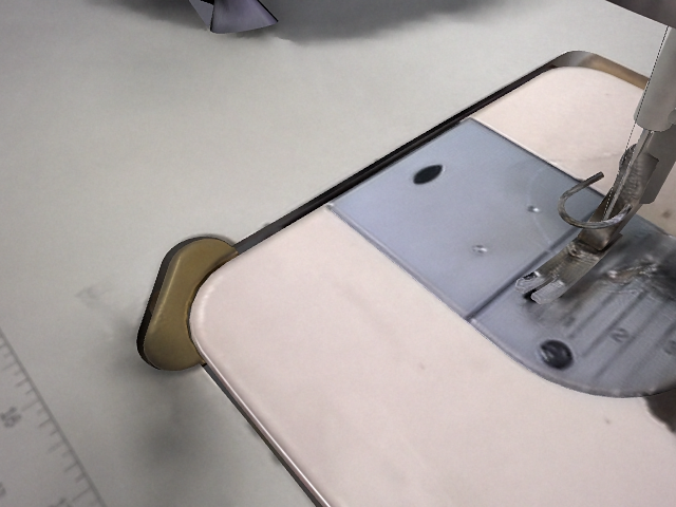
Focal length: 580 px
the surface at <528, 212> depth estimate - 16.3 centimetres
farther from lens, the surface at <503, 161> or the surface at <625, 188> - The surface at <503, 161>
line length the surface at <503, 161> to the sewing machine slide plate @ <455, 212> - 2.8 centimetres
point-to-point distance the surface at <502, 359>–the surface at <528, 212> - 5.0 centimetres
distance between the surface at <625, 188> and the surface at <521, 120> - 6.2 centimetres
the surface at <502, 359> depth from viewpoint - 13.2 centimetres
